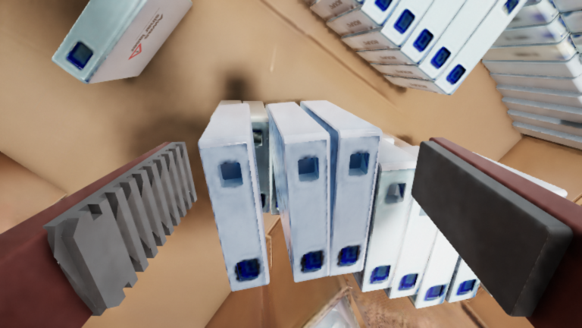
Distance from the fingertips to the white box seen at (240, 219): 2.0 in.
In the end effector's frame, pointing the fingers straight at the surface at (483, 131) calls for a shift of 9.6 in right and 2.3 in down.
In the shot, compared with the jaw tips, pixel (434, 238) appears lower.
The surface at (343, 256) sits 3.2 in from the gripper's fingertips.
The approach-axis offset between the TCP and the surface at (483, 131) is 10.1 in.
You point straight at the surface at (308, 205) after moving 0.2 in right and 1.3 in down.
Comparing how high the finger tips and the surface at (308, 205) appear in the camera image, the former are higher.
